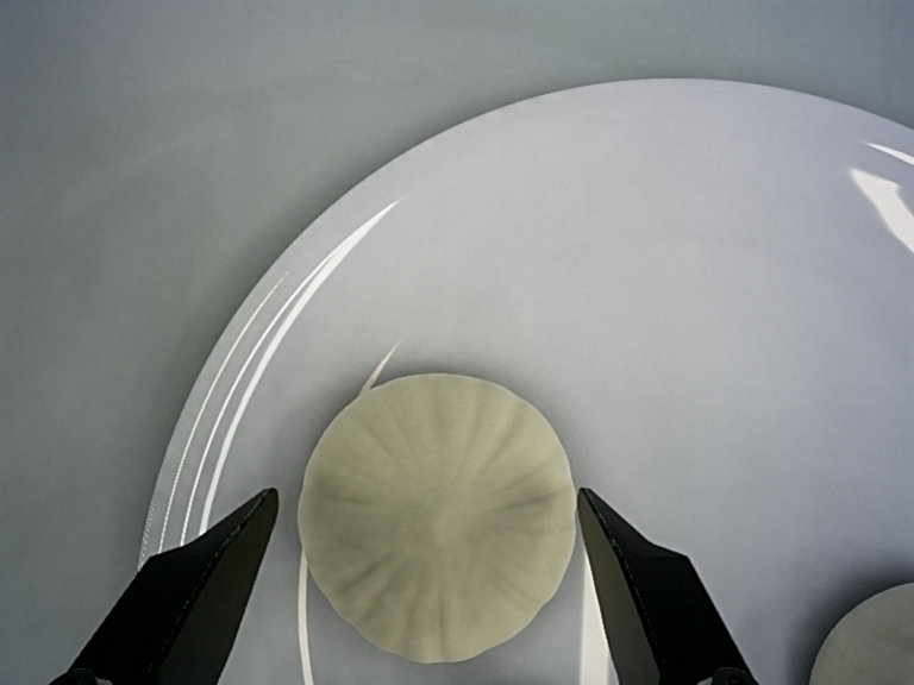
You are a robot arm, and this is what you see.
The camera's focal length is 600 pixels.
Operator: Distance the end effector must still advance to draw level with the point at (290, 215)?
1) 0.16m
2) 0.08m
3) 0.30m
4) 0.05m
Robot: 2
Operator: In which direction and by how much should the end effector translate sideways to align with the point at (824, 322)?
1) left 0.13m
2) right 0.13m
Robot: 2
Operator: I need to center on the point at (16, 46). Shift left or right?
1) left
2) right
Robot: 1
